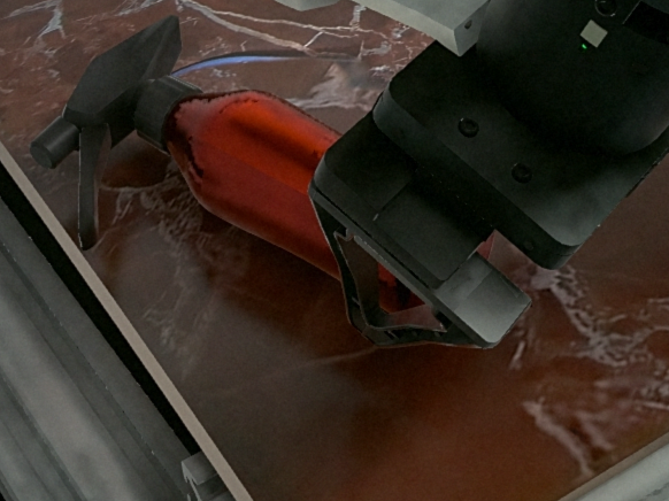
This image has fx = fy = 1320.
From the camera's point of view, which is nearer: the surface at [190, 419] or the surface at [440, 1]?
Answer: surface at [440, 1]
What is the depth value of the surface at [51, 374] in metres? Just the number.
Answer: 0.496
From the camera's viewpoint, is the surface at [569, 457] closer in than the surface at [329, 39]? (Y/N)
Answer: Y.
